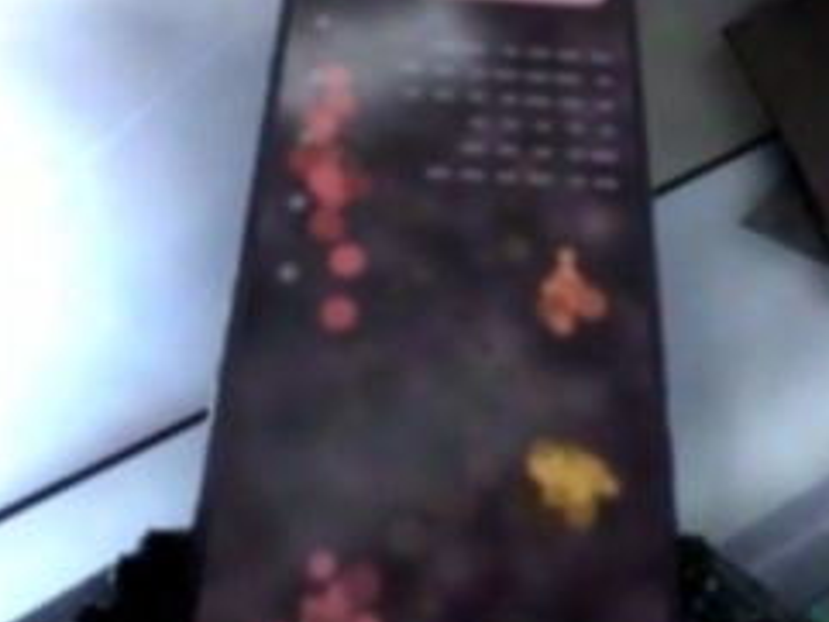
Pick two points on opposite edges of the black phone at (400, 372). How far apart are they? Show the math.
True size ~ 7.5 cm
Opposite edges: (217, 372), (667, 372)
Size in the image = 667 - 217 = 450 px
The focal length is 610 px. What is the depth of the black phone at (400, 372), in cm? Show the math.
Distance = focal length * true size / size in the image = 610 * 7.5 / 450 = 10.2 cm
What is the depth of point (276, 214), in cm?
11.0
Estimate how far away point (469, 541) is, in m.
0.09
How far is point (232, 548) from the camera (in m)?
0.09
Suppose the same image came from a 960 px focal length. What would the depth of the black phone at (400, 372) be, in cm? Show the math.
Distance = focal length * true size / size in the image = 960 * 7.5 / 450 = 16.0 cm
